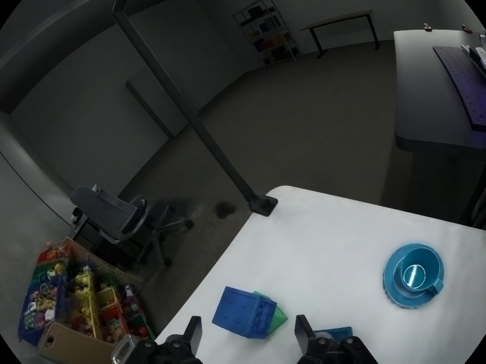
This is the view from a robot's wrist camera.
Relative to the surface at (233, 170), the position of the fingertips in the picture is lower.
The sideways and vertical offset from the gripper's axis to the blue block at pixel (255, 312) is 0.009 metres to the right and 0.020 metres down.
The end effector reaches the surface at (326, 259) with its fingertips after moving 0.132 metres to the right, 0.007 metres up and 0.140 metres forward.
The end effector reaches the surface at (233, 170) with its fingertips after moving 0.025 metres to the left, 0.168 metres up and 0.249 metres forward.
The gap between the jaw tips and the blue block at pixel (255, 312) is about 0.047 metres.
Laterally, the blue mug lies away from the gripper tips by 0.236 metres to the right.
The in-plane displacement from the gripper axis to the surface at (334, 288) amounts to 0.134 metres to the right and 0.030 metres down.
